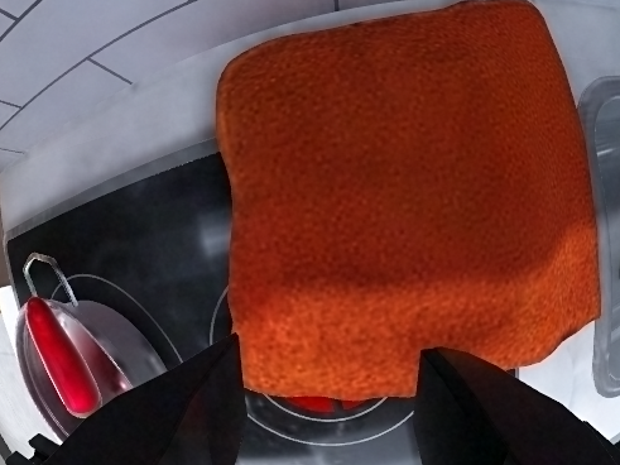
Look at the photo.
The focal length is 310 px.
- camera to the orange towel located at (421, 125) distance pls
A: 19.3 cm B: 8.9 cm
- B: 8.9 cm
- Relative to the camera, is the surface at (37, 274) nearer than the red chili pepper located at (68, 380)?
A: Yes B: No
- B: No
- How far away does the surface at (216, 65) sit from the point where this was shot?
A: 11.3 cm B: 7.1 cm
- A: 11.3 cm
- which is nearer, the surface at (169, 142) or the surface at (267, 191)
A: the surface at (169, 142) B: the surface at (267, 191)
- B: the surface at (267, 191)
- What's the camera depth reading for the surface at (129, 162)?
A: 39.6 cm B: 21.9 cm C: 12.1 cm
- C: 12.1 cm
